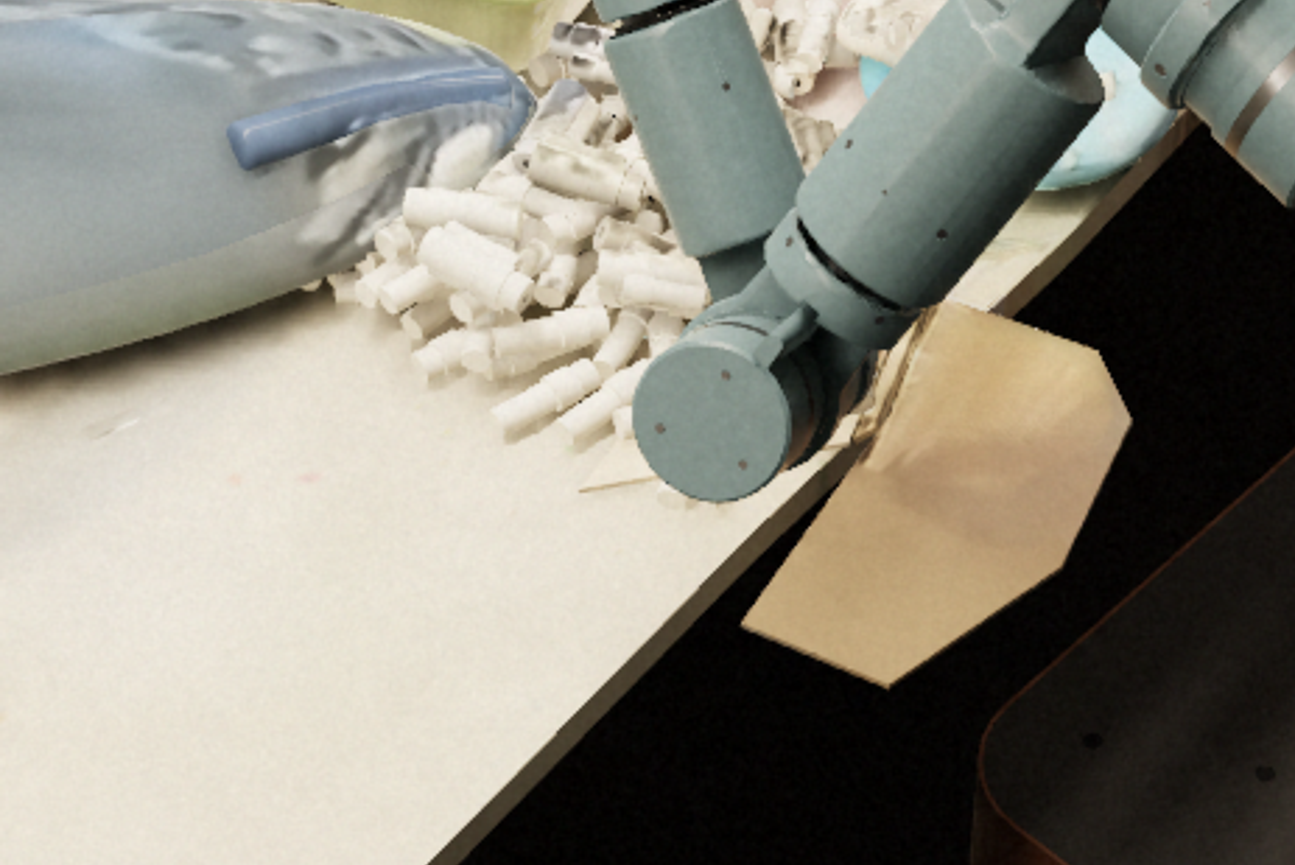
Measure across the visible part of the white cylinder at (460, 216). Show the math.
Real size ≈ 6.3 cm
Edge pixels: (403, 208), (522, 225)
Apparent size = √((522 − 403)² + (225 − 208)²) = 120 px
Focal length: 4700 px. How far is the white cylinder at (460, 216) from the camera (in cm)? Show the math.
Depth = focal length × real size / apparent size = 4700 × 6.3 / 120 = 246.8 cm
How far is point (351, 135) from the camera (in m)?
2.468
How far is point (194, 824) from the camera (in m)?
2.292
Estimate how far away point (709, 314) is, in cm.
210.6
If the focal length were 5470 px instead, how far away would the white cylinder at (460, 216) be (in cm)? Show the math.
Depth = focal length × real size / apparent size = 5470 × 6.3 / 120 = 287.2 cm
